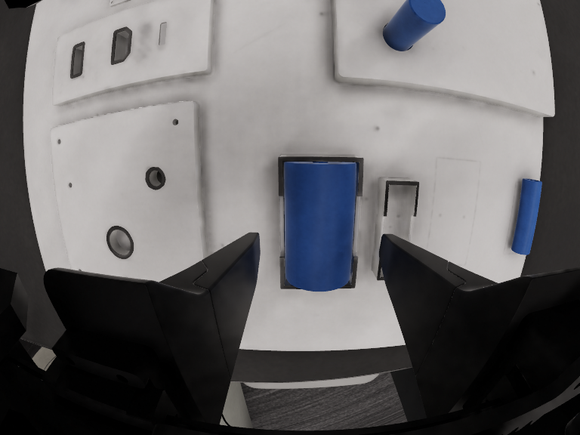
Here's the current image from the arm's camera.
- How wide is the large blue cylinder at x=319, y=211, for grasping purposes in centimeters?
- 3.1 cm.
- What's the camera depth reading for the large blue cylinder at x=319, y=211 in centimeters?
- 11.3 cm.
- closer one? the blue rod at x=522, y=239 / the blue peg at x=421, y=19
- The blue peg.
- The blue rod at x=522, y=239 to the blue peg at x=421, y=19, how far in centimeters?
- 14.9 cm.
